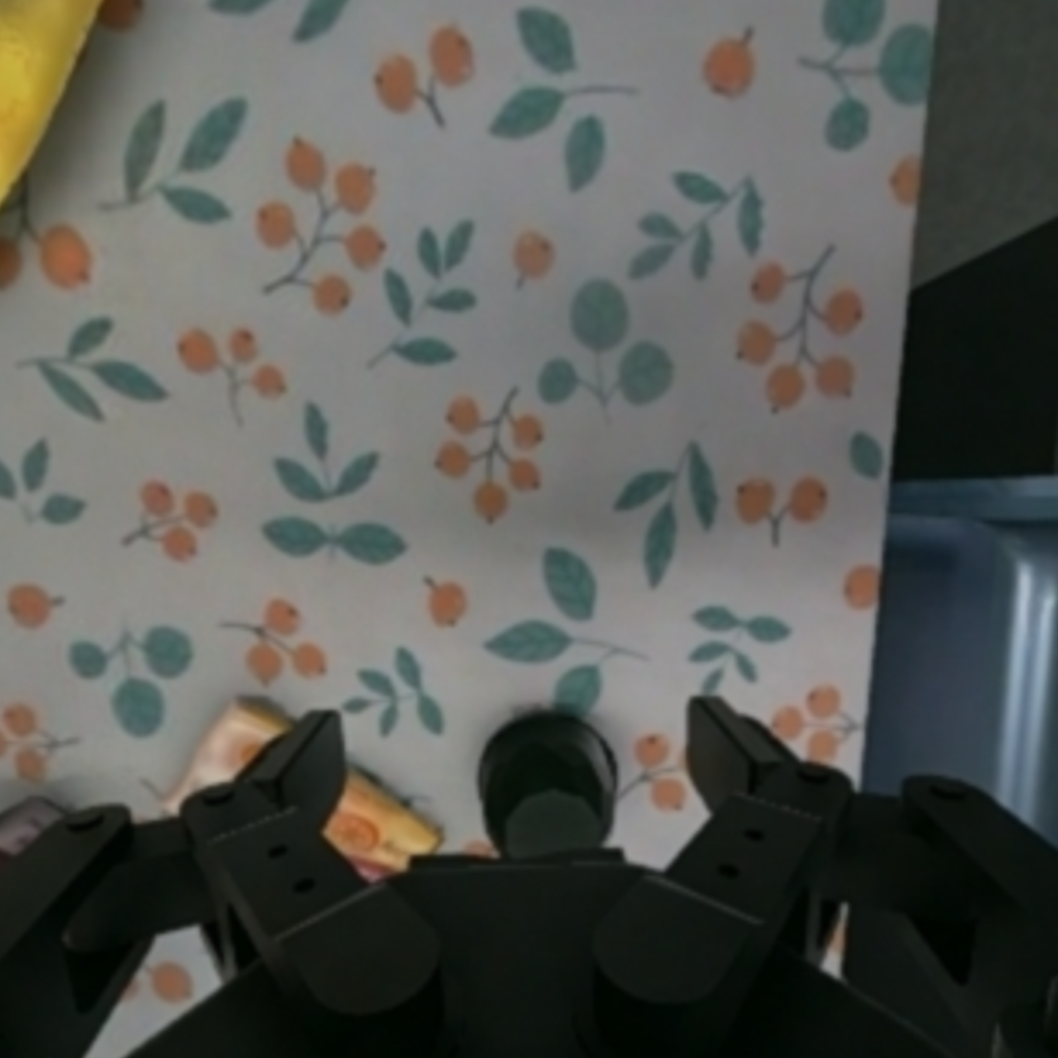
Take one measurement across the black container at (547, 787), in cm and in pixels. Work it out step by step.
Physical size ≈ 6.8 cm
Endpoints: (482, 787), (612, 787)
Apparent size = 612 − 482 = 130 px
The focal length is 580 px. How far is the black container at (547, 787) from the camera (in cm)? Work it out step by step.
Depth = focal length × physical size ÷ apparent size = 580 × 6.8 ÷ 130 = 30.3 cm
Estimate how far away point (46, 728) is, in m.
0.35
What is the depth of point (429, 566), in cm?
33.7
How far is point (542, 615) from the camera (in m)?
0.34
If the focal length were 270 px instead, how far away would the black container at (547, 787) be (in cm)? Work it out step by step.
Depth = focal length × physical size ÷ apparent size = 270 × 6.8 ÷ 130 = 14.1 cm
